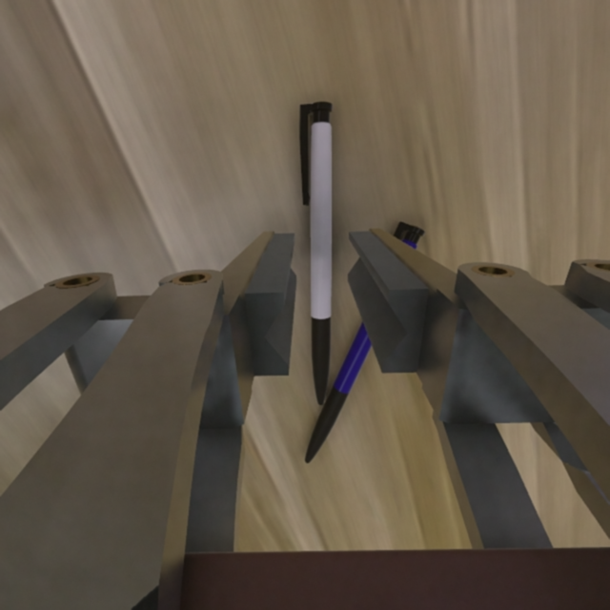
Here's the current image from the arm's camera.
Camera-to-white pen at x=321, y=132 range (mm)?

~124 mm

420 mm — is the blue pen at x=322, y=422 closer than that to the camera? Reply YES or NO.

YES

The surface at x=436, y=536 vs the surface at x=425, y=328: how much deeper into the scene is the first (mm)?

~167 mm

How far away from the viewer does the surface at x=185, y=353 sit (mm)?

~29 mm

what depth is the surface at x=26, y=59 at
Measure in mm.

~111 mm

what is distance of the surface at x=58, y=93 to the camera
Measure in mm.

~115 mm

